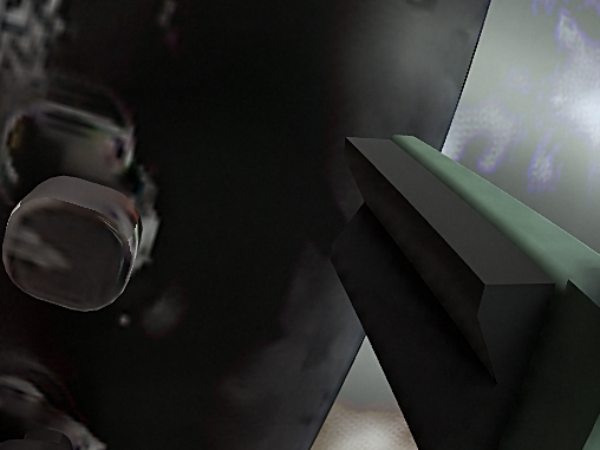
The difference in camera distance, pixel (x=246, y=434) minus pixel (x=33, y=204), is 2.8 in.
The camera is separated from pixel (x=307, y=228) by 7.2 in.
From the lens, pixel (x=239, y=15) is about 6.3 in away.
